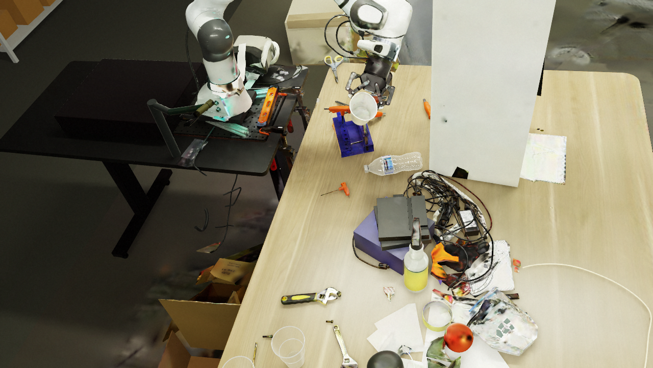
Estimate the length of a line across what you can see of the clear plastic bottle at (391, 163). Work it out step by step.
Real size ≈ 18.9 cm
Edges: (367, 168), (422, 159)
Apparent size = √((422 - 367)² + (168 - 159)²) = 56 px
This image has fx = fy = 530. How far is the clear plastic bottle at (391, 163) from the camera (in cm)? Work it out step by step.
Distance = focal length × real size / apparent size = 530 × 18.9 / 56 = 178.9 cm
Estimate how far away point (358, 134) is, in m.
2.04
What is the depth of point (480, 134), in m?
1.65
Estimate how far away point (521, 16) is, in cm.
133.1
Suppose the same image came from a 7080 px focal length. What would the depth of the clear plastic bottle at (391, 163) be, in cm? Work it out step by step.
Distance = focal length × real size / apparent size = 7080 × 18.9 / 56 = 2389.5 cm
